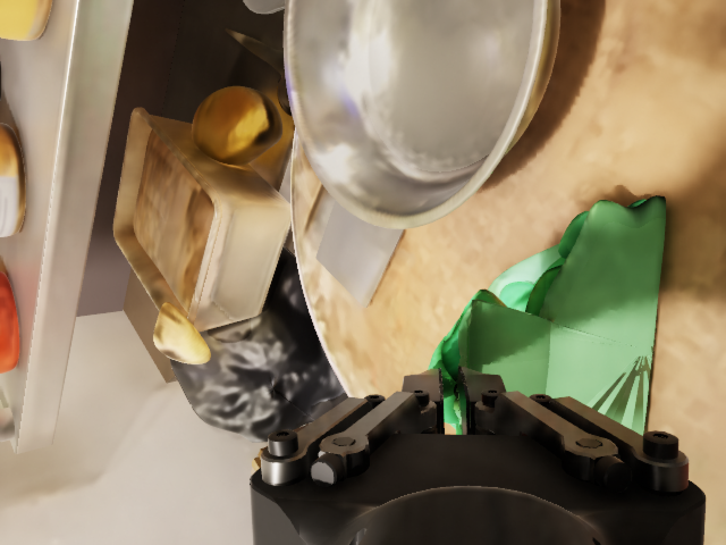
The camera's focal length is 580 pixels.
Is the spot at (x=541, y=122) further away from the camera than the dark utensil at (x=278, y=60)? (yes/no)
No.
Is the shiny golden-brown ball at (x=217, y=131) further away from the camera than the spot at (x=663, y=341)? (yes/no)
Yes.
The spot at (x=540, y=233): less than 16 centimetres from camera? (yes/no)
No.
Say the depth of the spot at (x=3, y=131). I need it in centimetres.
38.6 centimetres.
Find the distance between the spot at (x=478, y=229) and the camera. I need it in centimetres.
35.9 centimetres.
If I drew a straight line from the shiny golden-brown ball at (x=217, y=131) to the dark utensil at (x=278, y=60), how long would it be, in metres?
0.092 metres.
